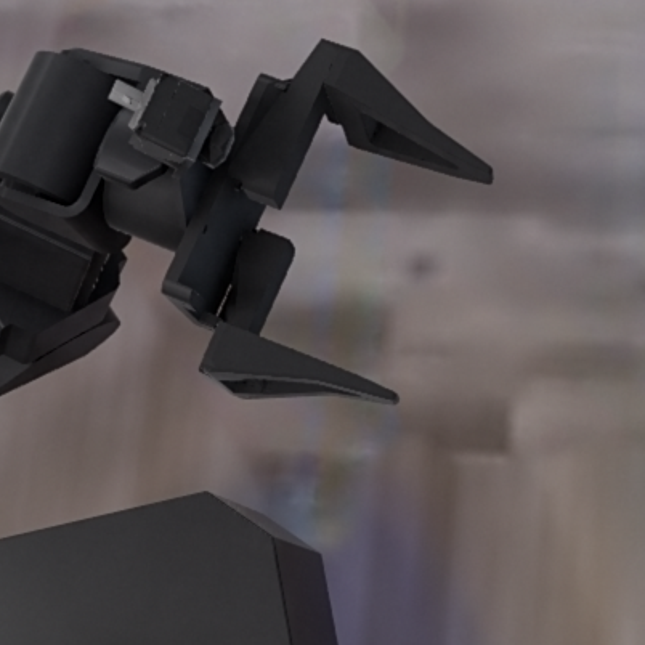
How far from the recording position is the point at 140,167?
534 millimetres

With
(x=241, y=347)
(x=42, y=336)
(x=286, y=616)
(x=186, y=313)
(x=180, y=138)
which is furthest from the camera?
(x=286, y=616)

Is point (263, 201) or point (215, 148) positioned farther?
point (263, 201)

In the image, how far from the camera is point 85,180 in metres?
0.557

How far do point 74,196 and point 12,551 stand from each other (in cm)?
88.9

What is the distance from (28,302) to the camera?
74.8 centimetres

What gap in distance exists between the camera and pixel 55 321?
0.749 metres

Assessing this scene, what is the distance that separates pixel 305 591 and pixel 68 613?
24.8 cm

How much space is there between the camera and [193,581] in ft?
4.297

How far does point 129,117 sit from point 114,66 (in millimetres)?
30

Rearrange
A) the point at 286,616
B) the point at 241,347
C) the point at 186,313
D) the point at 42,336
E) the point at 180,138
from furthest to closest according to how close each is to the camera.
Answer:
the point at 286,616 > the point at 42,336 > the point at 186,313 > the point at 241,347 > the point at 180,138

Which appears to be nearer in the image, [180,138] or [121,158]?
[180,138]

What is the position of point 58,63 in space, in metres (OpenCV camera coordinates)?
(-0.113, -0.111, 0.557)

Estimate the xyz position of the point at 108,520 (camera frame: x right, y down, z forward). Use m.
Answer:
(-0.223, 0.206, 1.347)

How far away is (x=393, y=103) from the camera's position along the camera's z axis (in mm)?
534

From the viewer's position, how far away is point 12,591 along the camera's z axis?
1.353 m

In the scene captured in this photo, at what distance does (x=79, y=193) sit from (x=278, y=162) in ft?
0.298

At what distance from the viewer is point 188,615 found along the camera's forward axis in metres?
1.302

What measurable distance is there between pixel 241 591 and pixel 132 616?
0.118 metres

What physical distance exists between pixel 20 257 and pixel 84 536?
0.713 meters

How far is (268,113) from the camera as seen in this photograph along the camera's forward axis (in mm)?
535

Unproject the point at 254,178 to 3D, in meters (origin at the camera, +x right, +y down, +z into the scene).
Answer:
(-0.028, -0.058, 0.526)
